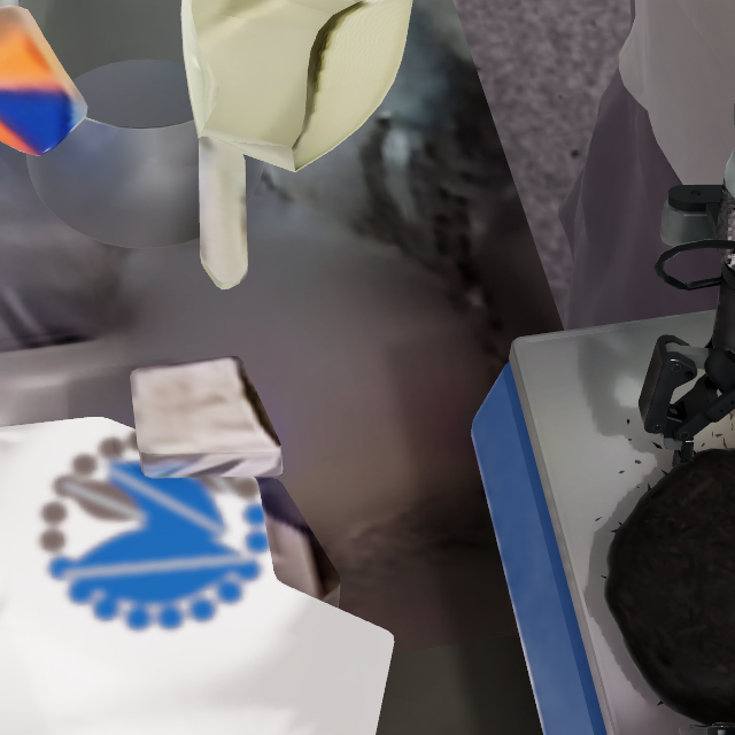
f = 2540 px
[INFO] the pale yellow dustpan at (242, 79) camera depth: 1.82m
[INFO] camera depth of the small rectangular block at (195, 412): 1.76m
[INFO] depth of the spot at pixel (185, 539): 1.74m
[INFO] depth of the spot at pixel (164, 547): 1.74m
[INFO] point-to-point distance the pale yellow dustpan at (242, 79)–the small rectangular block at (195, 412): 0.25m
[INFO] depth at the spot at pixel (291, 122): 1.80m
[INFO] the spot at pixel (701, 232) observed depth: 1.59m
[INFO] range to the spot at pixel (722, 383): 1.57m
